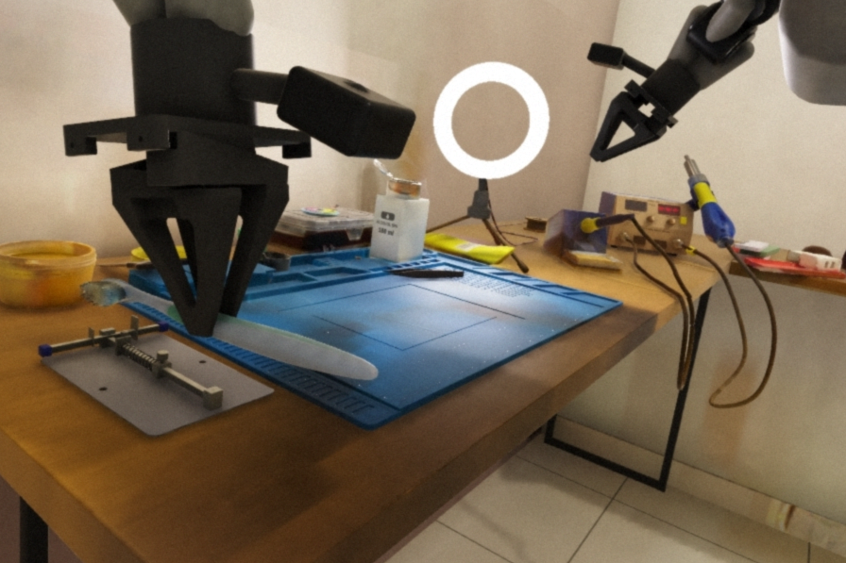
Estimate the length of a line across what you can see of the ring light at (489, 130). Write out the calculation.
Physical size ≈ 21.9 cm
Endpoints: (475, 218), (500, 63)
Apparent size = √((500 - 475)² + (218 - 63)²) = 157 px
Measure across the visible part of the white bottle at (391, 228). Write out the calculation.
Physical size ≈ 6.9 cm
Endpoints: (373, 226), (425, 232)
Apparent size = √((425 - 373)² + (232 - 226)²) = 52 px
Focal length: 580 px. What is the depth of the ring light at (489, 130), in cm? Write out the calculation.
Distance from the camera = focal length × physical size / apparent size = 580 × 21.9 / 157 = 80.9 cm
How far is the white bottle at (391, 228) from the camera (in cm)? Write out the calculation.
Distance from the camera = focal length × physical size / apparent size = 580 × 6.9 / 52 = 77.0 cm
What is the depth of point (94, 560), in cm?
22.6
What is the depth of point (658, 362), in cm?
168.1
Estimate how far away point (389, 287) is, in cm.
61.5
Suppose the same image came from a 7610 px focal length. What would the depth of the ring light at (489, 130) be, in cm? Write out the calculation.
Distance from the camera = focal length × physical size / apparent size = 7610 × 21.9 / 157 = 1061.5 cm
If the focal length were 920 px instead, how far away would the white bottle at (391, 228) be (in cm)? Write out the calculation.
Distance from the camera = focal length × physical size / apparent size = 920 × 6.9 / 52 = 122.1 cm
